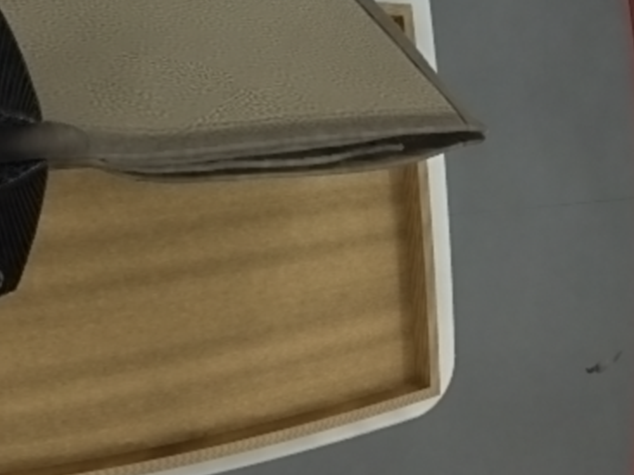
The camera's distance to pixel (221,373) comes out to 37.5 centimetres.
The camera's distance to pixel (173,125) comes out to 23.0 centimetres.
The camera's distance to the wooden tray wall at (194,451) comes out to 35.1 centimetres.
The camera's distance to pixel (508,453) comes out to 163.6 centimetres.
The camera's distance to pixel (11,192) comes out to 15.6 centimetres.
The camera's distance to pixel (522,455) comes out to 166.5 centimetres.
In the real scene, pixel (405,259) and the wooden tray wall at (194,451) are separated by 18.3 centimetres, point to point.
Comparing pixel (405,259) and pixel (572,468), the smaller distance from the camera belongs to pixel (405,259).
